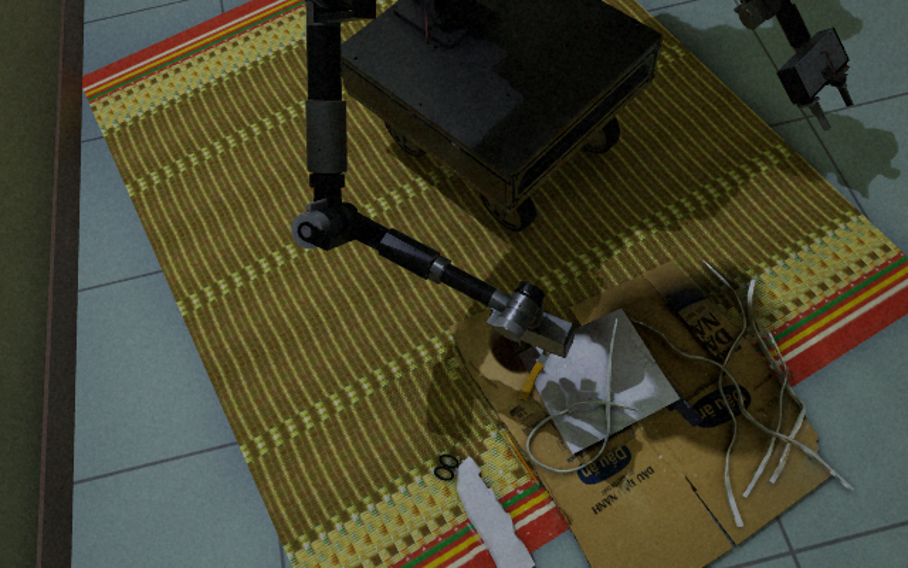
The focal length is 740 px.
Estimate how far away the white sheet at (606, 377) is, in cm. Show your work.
Real span ≈ 27.2 cm
Endpoints: (549, 414), (648, 350)
Span in pixels = √((648 - 549)² + (414 - 350)²) = 118 px
Depth = focal length × real span / span in pixels = 740 × 27.2 / 118 = 170.6 cm
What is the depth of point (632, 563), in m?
1.463
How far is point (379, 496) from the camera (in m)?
1.575
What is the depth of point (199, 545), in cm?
155.9
